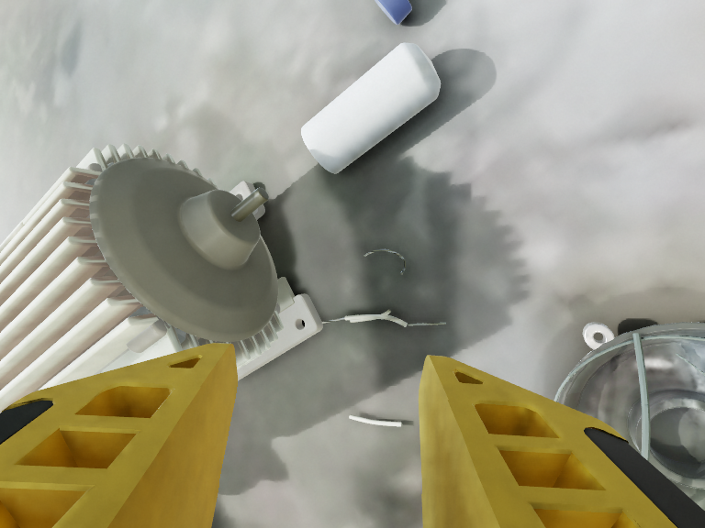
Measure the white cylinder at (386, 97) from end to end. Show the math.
Physical size ≈ 9.9 cm
Endpoints: (314, 157), (431, 60)
Size in the image = √((431 − 314)² + (157 − 60)²) = 152 px
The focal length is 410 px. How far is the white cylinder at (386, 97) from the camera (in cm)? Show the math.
Depth = focal length × physical size / size in the image = 410 × 9.9 / 152 = 26.7 cm
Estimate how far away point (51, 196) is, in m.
0.211
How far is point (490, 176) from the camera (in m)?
0.281
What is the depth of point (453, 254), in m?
0.292
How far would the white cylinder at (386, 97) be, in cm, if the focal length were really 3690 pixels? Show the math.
Depth = focal length × physical size / size in the image = 3690 × 9.9 / 152 = 240.3 cm
